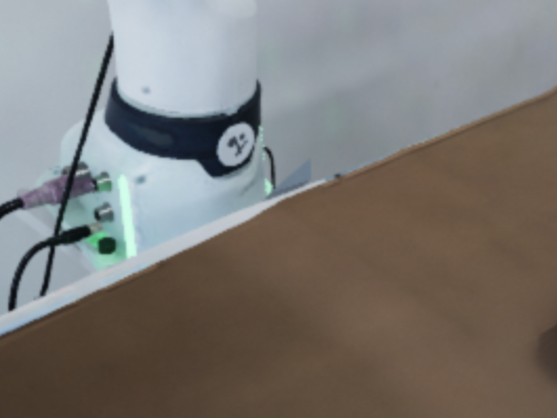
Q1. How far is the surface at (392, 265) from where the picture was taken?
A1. roughly 706 millimeters

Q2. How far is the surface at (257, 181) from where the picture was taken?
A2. roughly 891 millimeters

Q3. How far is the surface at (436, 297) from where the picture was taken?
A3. roughly 678 millimeters

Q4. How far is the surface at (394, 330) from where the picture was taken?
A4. roughly 649 millimeters

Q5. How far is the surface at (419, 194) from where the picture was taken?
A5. roughly 788 millimeters

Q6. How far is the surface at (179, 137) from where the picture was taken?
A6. roughly 813 millimeters

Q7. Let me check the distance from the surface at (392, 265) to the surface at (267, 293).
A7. roughly 88 millimeters

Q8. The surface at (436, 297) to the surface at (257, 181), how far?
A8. roughly 257 millimeters

